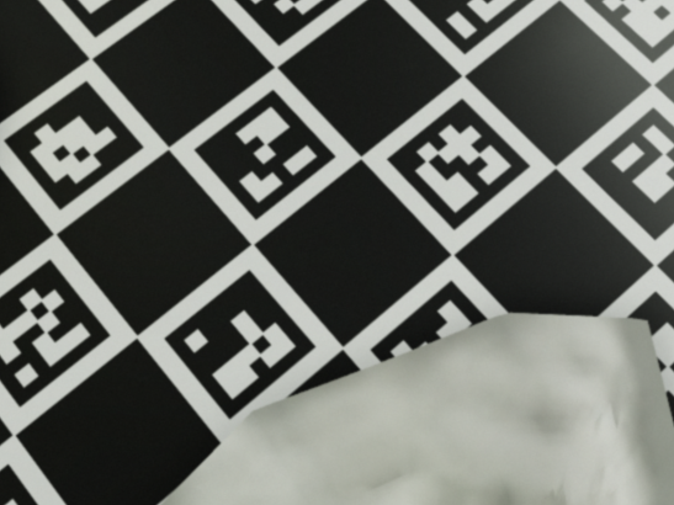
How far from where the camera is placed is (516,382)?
100mm

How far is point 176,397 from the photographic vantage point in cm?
12.4

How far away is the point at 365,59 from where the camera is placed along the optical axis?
137 millimetres

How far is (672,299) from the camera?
119 millimetres

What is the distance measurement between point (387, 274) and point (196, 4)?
0.053m

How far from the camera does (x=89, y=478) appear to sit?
0.122 meters

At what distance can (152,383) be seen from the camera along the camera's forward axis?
12.5cm

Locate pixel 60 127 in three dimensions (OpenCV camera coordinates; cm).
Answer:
(-4.0, -1.8, 14.0)

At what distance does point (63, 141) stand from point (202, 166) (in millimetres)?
21

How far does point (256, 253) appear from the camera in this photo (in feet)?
0.424

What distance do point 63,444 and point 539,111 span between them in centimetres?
8.0

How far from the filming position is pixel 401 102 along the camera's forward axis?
13.4 cm

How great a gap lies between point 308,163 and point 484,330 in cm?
4.3

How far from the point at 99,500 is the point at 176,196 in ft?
0.141

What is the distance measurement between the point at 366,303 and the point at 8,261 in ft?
0.168

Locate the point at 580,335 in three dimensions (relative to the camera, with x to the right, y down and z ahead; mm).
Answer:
(28, 10, 103)

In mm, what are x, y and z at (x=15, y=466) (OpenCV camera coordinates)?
(-42, 28, 124)

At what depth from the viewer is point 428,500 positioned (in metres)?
0.096
